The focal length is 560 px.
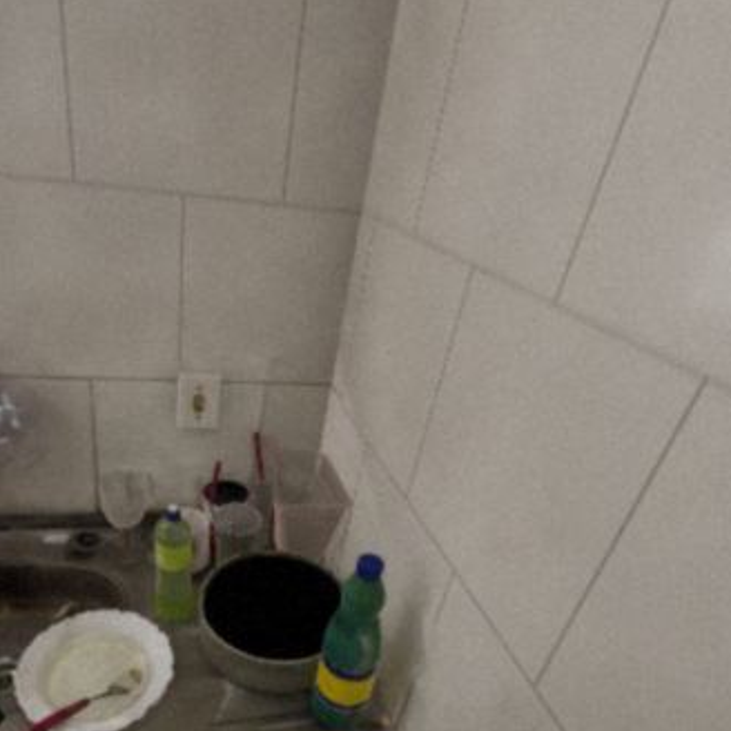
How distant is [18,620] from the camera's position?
2.857 feet

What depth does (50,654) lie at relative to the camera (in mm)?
700

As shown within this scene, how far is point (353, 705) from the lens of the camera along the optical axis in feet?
2.329

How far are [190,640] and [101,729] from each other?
220mm

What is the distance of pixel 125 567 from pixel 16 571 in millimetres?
200

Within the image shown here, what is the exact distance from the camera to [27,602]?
895 mm

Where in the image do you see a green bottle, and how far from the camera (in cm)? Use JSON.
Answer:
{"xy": [335, 700], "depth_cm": 70.6}

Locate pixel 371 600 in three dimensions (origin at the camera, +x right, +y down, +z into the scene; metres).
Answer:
(-0.009, 0.330, 0.679)

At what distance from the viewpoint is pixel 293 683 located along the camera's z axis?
754mm

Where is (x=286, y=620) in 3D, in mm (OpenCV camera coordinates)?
(-146, 442, 819)

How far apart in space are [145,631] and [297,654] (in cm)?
25.1

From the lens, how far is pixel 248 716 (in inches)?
27.80

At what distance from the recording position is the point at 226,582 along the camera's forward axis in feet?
2.852

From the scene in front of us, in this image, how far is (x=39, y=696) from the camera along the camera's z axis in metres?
0.629

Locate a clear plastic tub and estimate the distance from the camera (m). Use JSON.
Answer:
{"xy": [322, 509], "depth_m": 0.931}
